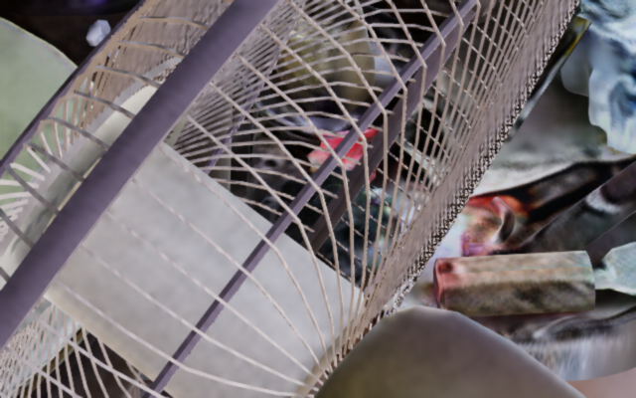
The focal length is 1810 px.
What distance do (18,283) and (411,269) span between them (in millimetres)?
237

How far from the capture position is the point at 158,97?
492mm

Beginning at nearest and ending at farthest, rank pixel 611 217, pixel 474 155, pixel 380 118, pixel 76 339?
pixel 474 155
pixel 76 339
pixel 611 217
pixel 380 118

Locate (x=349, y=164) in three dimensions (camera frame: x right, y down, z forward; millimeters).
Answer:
(22, -24, 1265)

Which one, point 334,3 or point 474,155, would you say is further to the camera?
point 334,3

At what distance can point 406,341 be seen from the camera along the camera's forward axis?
0.687 meters

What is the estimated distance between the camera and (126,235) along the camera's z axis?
0.698m

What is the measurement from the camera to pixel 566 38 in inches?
49.06

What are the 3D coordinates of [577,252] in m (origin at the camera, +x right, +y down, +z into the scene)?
(0.172, 0.035, 1.199)

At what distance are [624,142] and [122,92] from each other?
653 mm

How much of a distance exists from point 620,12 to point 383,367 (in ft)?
2.210

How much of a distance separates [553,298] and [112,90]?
1.865ft

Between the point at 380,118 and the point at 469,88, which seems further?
the point at 380,118

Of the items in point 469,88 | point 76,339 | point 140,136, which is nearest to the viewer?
point 140,136

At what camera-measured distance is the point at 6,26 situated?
1301mm

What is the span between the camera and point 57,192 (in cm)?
73.1

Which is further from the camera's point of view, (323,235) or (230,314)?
(323,235)

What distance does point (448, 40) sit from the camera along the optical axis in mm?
915

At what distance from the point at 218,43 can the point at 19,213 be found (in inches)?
7.77

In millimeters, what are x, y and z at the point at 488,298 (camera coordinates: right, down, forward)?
(110, 65, 1174)

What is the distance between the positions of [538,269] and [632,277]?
67mm

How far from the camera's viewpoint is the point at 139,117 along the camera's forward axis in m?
0.490

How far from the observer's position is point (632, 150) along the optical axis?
1.267 m
